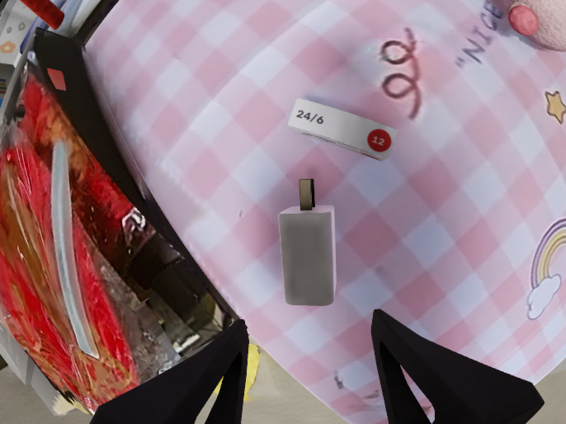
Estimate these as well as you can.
**how much further does the gripper need to advance to be level with the small white product box at [359, 137]**
0.039 m

**With depth held fixed, what translation aligns the gripper with the small white product box at [359, 137]?**
0.025 m right / 0.077 m up

**How far ahead of the fingertips, along the approach axis, is pixel [49, 190]?**
0.032 m

**How far sideways, vertically and forward or back is pixel [77, 339] from the tool tip?**
0.185 m left / 0.053 m down / 0.010 m forward

**I'd like the distance from the camera to pixel [39, 323].**
0.168 m

